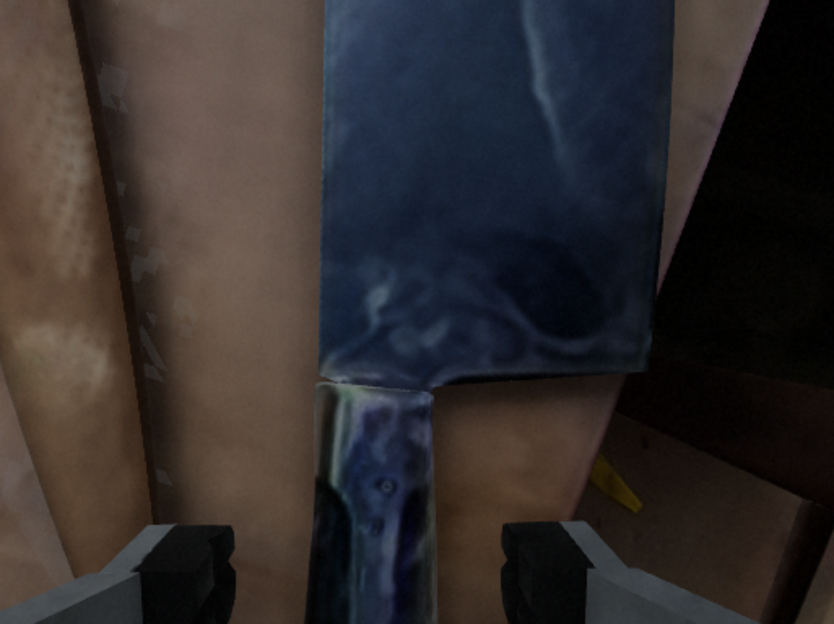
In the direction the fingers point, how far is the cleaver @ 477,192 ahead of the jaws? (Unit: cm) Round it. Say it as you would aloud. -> two centimetres
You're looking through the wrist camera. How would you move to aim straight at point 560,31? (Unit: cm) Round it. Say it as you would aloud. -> right four centimetres and up eleven centimetres
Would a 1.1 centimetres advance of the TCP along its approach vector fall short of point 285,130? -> yes
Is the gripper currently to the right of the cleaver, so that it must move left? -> no
